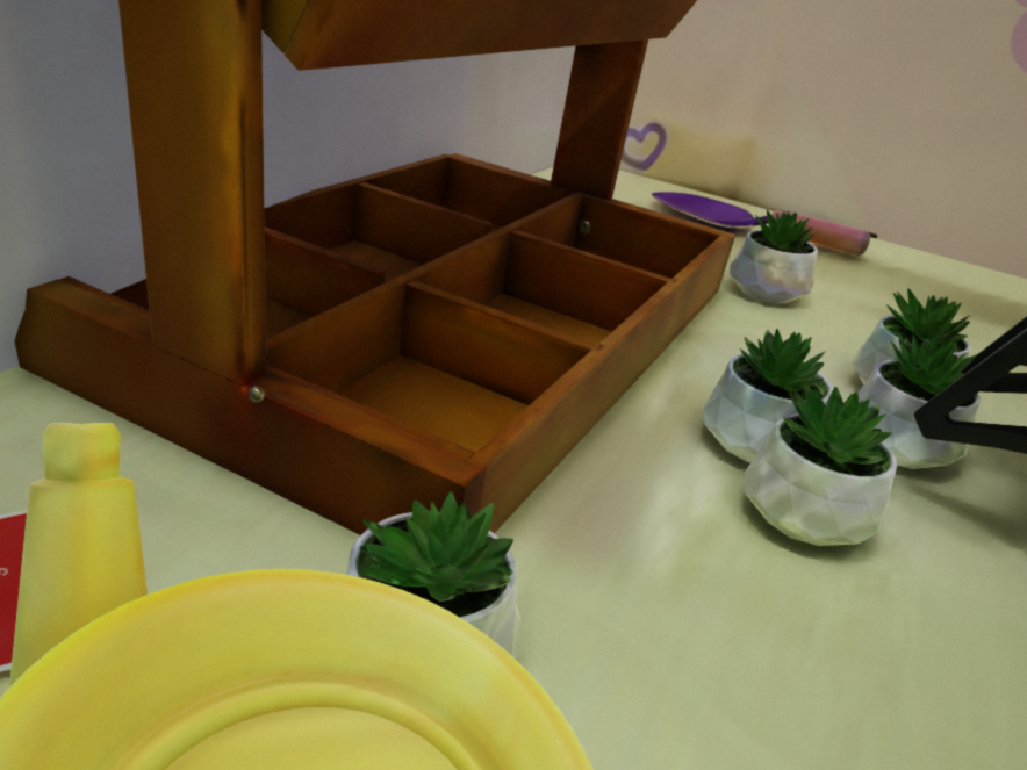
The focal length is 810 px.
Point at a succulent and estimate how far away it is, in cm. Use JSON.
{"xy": [788, 253], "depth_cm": 61.4}
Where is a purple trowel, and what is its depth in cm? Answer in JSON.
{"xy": [705, 207], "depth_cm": 83.3}
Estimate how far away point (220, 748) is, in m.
0.126
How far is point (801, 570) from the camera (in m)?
0.360
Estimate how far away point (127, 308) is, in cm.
37.7
